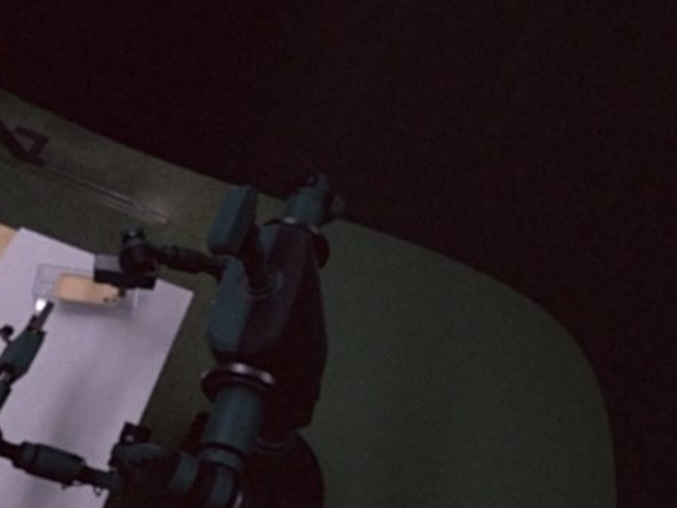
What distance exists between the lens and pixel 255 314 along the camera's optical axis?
121.7cm

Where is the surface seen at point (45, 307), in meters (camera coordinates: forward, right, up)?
(1.287, -0.580, -0.106)

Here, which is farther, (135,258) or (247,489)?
(135,258)

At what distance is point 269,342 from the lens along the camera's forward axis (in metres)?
1.17

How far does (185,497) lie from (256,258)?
0.43 metres

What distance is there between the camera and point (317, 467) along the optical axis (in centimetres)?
213.9

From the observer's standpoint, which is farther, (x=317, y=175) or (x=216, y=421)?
(x=317, y=175)

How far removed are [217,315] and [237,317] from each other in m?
0.04

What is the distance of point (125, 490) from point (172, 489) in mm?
339

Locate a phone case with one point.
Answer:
(85, 290)

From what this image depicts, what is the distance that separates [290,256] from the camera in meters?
1.31

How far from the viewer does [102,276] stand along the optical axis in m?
1.60

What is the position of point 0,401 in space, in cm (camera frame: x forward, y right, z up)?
(120.4, -63.0, -27.5)

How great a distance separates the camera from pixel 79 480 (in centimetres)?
125.2

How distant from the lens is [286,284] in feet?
4.13

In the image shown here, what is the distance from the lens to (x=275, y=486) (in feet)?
6.72

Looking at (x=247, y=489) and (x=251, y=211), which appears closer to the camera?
(x=247, y=489)

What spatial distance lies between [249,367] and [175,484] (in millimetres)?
234
